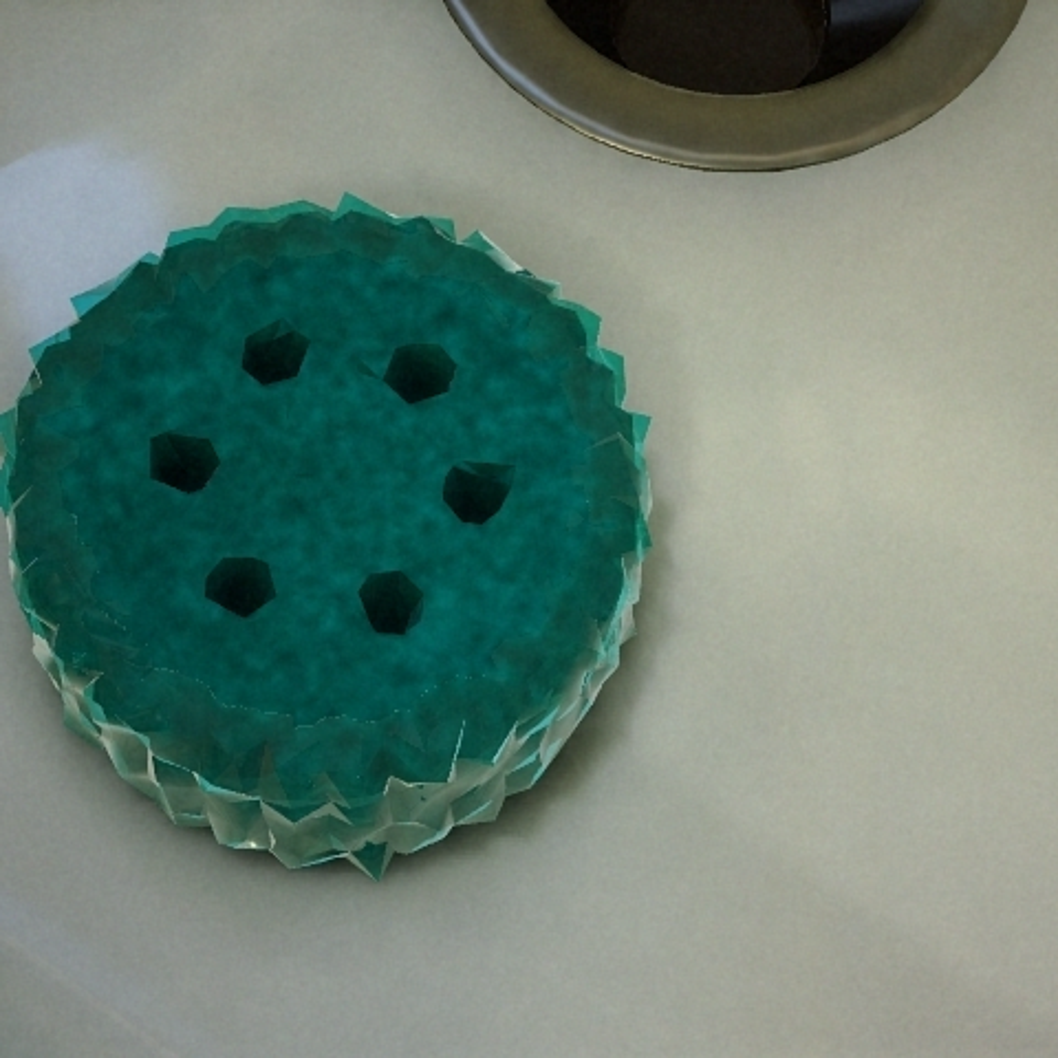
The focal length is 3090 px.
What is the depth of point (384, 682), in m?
0.46
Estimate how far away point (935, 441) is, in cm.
52.8
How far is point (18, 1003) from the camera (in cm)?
47.5
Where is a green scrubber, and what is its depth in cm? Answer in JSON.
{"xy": [441, 490], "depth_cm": 47.5}
